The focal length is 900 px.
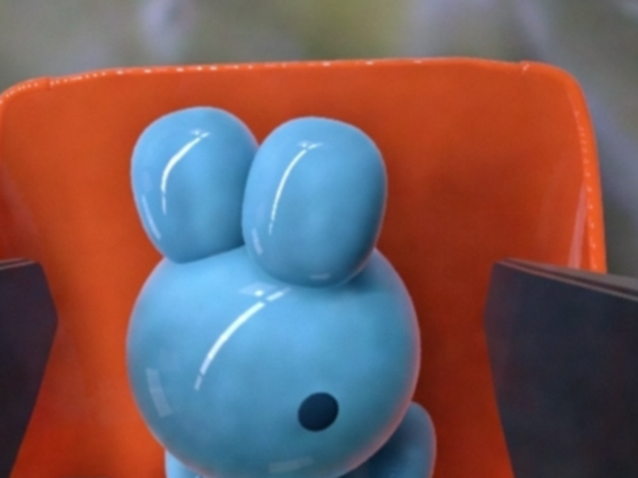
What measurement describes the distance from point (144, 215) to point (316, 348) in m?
0.028

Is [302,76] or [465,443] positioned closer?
[302,76]

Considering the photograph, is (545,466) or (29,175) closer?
(545,466)

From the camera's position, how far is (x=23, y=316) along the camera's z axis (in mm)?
107

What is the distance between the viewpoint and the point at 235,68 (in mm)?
133

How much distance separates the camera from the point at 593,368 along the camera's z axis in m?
0.074

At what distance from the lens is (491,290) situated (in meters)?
0.115

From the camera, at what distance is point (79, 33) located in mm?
172

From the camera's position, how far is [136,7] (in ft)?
0.563

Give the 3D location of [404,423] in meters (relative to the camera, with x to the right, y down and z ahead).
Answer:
(0.013, 0.028, 0.138)

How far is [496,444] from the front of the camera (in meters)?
0.161

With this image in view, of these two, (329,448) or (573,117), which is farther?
(573,117)

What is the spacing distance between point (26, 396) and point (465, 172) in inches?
2.85

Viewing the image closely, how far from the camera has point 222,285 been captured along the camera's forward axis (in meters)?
0.109

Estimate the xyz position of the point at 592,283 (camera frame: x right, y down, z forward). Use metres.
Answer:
(0.024, 0.004, 0.077)

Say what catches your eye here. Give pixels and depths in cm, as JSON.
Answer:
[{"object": "blue toy rabbit", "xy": [281, 332], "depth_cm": 10.6}]

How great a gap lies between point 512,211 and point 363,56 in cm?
4.7
